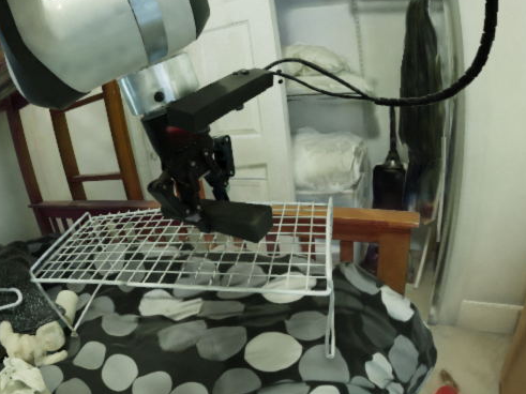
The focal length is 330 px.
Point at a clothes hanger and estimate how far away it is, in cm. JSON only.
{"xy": [2, 290], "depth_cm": 64.7}
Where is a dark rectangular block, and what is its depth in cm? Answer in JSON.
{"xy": [258, 215], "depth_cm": 40.2}
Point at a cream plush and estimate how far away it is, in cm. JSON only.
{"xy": [25, 346], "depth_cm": 55.8}
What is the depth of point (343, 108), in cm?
211.0
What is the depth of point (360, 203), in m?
2.022
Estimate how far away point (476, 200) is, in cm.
123.2
